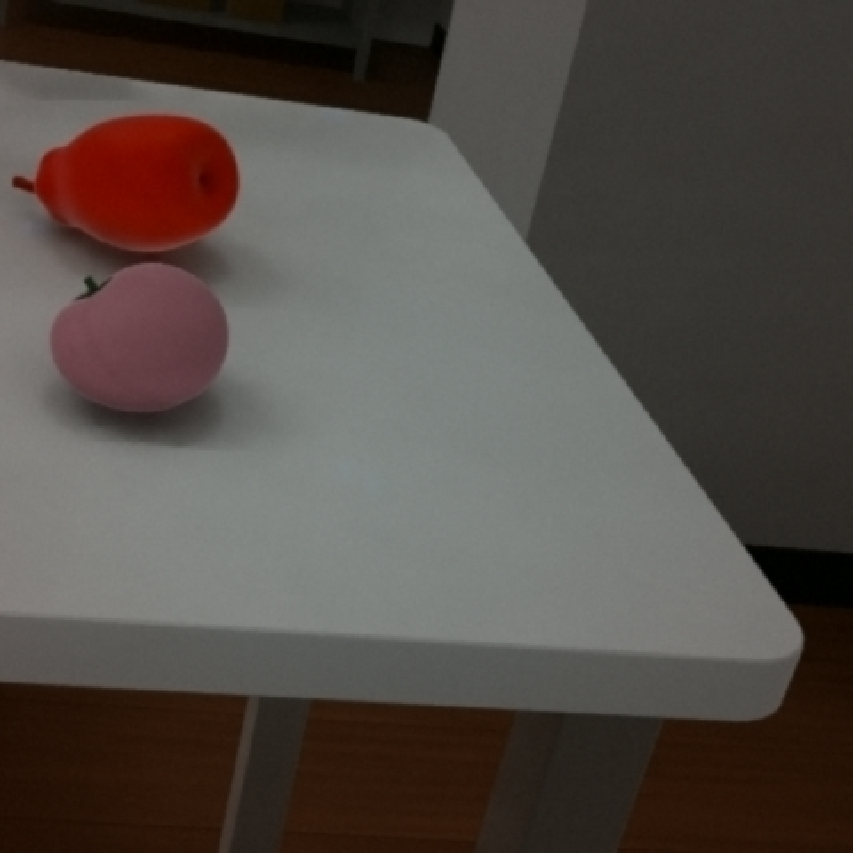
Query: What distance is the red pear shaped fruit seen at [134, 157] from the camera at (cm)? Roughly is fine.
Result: About 63 centimeters.
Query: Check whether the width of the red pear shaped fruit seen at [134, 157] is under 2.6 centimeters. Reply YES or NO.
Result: NO.
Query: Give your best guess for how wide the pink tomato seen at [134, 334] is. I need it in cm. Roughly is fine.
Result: About 6 centimeters.
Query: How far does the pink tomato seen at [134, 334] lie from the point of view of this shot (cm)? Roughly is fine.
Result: About 52 centimeters.
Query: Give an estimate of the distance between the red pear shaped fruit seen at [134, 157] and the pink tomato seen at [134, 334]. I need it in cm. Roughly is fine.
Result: About 14 centimeters.
